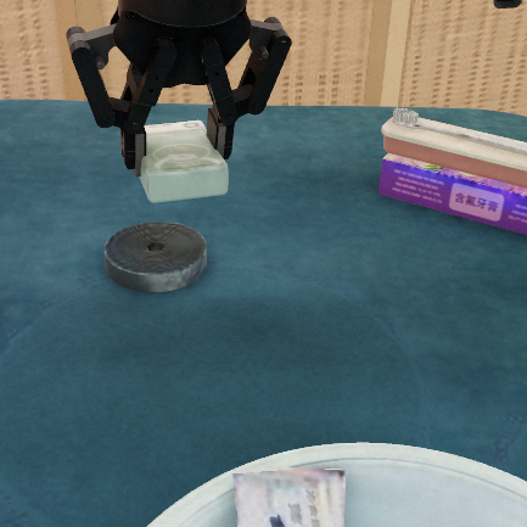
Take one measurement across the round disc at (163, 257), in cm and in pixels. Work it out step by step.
True span: about 8.3 cm
Edges: (104, 257), (206, 257)
Span in the image = 206 - 104 = 102 px
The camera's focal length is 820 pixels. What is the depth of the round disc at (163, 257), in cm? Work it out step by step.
Depth = focal length * true span / span in the image = 820 * 8.3 / 102 = 66.7 cm
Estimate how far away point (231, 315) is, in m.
0.637
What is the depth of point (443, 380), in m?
0.583
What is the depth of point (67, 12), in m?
1.263
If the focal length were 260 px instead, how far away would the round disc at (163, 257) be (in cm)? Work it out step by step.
Depth = focal length * true span / span in the image = 260 * 8.3 / 102 = 21.2 cm
